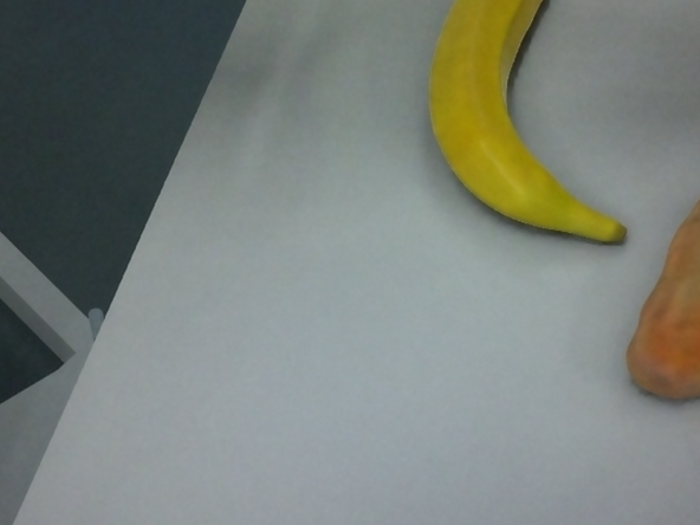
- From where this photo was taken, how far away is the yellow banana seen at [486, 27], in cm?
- About 102.3 centimetres
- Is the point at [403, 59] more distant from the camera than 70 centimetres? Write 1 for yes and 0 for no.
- 1
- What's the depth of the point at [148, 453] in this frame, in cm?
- About 92.4 centimetres
